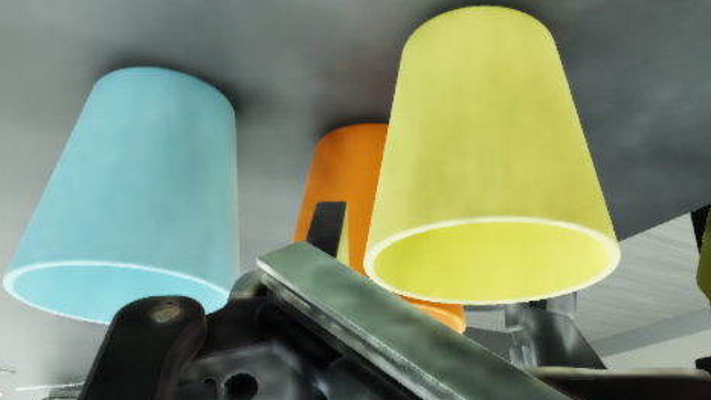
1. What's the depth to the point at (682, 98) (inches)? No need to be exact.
10 inches
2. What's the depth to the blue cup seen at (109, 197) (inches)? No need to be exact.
9 inches
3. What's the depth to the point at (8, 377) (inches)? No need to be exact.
34 inches
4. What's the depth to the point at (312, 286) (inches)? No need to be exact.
4 inches
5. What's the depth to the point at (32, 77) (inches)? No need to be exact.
11 inches
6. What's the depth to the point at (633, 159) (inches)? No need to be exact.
12 inches
